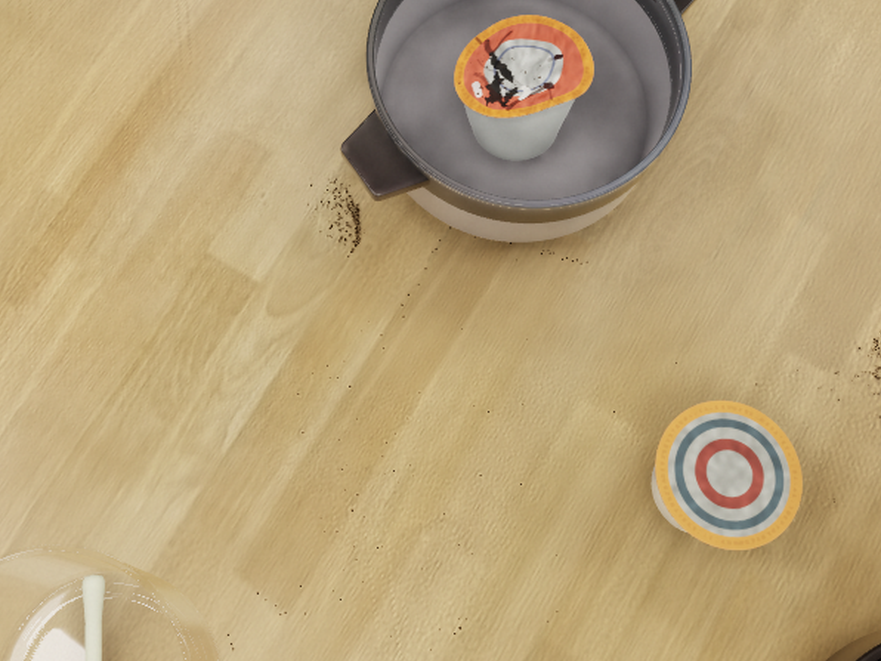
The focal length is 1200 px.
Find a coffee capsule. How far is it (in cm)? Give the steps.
Location: (521, 58)
Edge pixels: (478, 141), (557, 20)
Span in pixels = √((557 − 478)² + (141 − 20)²) = 145 px
Actual span ≈ 5.9 cm
Distance = focal length × actual span ÷ span in pixels = 1200 × 5.9 ÷ 145 = 48.8 cm
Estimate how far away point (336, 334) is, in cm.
48.4
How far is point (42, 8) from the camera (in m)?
0.54
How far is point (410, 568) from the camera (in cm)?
45.1
